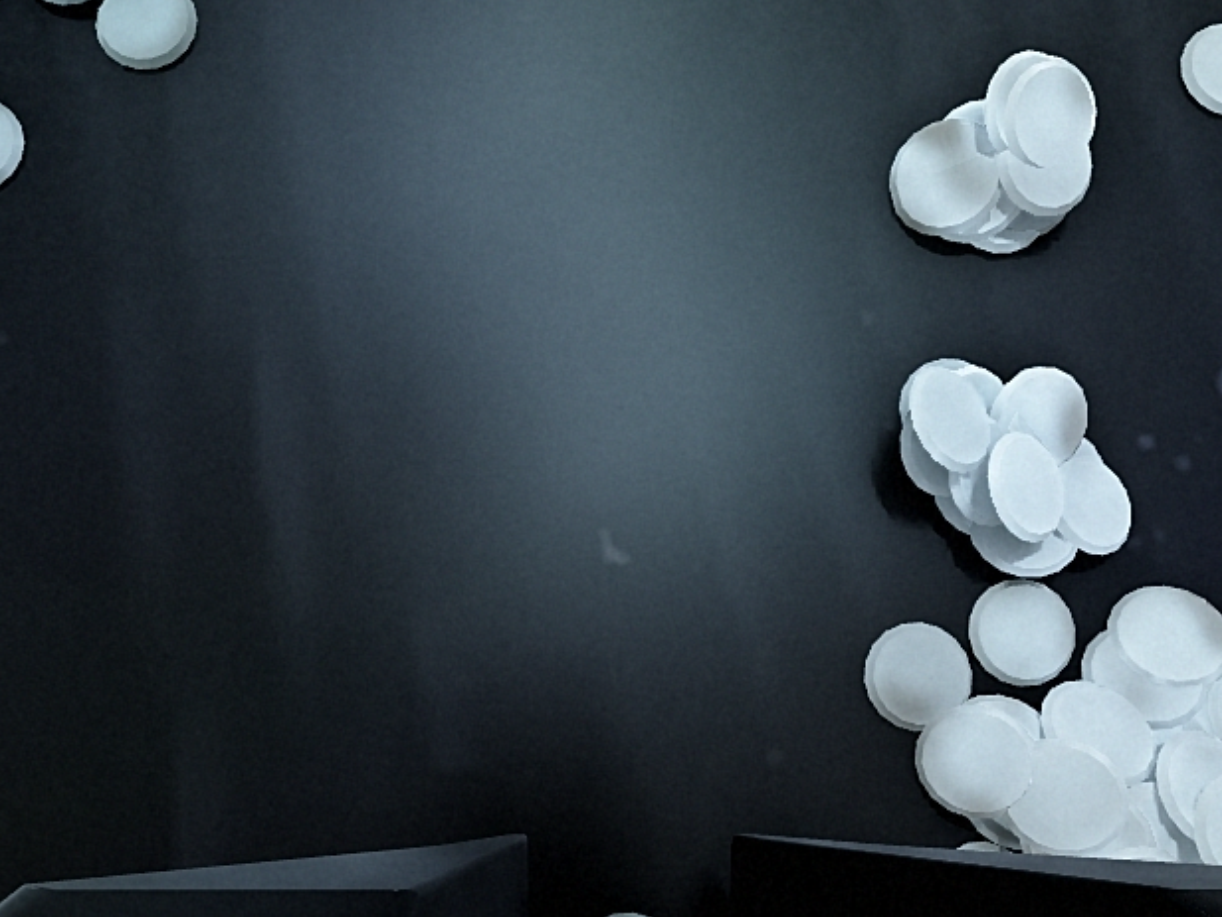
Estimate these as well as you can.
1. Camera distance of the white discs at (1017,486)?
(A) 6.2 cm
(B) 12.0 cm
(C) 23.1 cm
(B)
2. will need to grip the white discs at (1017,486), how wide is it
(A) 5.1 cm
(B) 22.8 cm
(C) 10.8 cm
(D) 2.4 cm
(D)
